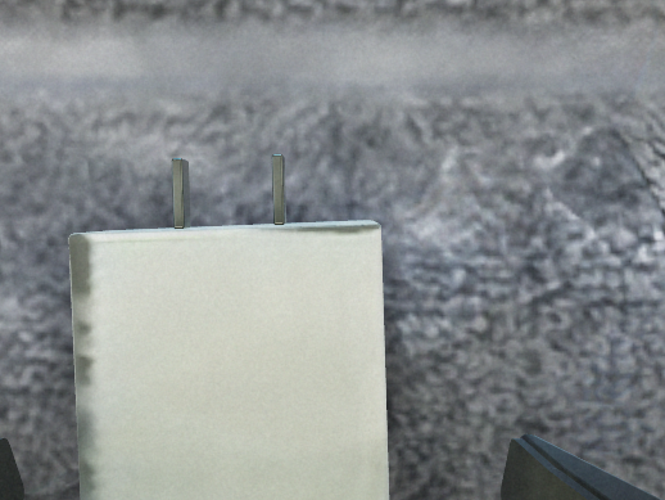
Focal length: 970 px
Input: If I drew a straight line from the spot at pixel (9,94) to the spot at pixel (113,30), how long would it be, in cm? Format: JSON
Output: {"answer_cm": 1.8}
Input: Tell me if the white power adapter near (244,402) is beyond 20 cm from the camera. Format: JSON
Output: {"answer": false}
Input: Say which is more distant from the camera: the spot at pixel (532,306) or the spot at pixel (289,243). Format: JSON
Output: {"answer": "spot at pixel (532,306)"}
